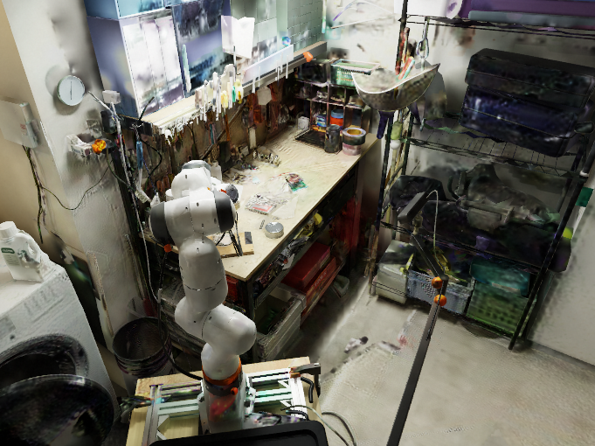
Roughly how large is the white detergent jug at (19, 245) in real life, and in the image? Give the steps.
Physical size ≈ 24.3 cm
Endpoints: (7, 221), (37, 280)
Apparent size = √((37 − 7)² + (280 − 221)²) = 66 px
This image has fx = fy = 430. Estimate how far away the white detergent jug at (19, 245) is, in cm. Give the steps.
Distance = focal length × physical size ÷ apparent size = 430 × 24.3 ÷ 66 = 158.3 cm
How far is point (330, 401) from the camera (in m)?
2.240
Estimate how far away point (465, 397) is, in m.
2.245
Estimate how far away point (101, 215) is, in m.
1.829
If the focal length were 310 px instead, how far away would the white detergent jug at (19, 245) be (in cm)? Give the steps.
Distance = focal length × physical size ÷ apparent size = 310 × 24.3 ÷ 66 = 114.1 cm
